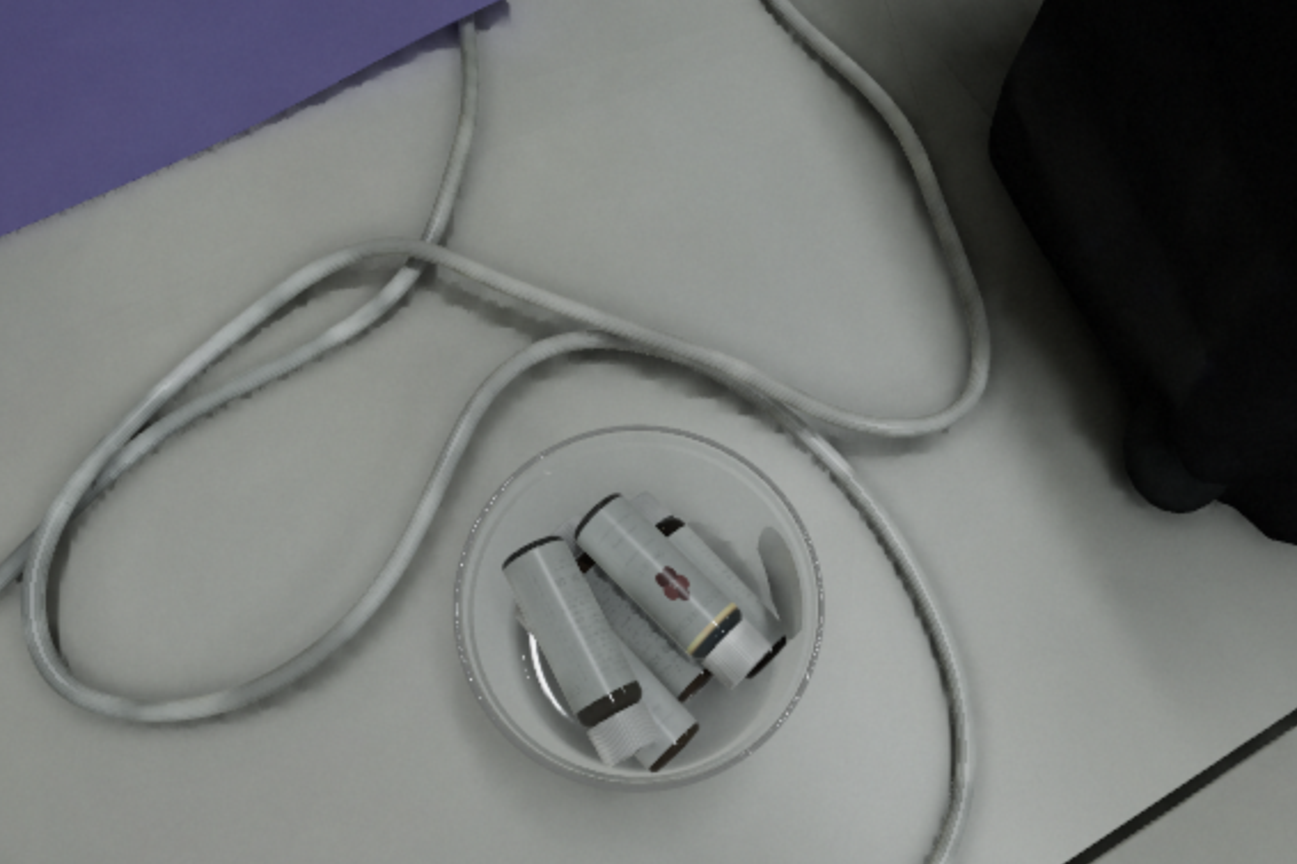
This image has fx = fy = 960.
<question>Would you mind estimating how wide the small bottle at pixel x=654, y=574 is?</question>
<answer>2.3 cm</answer>
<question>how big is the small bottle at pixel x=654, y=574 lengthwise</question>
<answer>7.7 cm</answer>
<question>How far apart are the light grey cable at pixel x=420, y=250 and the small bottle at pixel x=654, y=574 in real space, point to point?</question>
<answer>16.8 cm</answer>
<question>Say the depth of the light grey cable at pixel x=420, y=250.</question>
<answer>38.4 cm</answer>
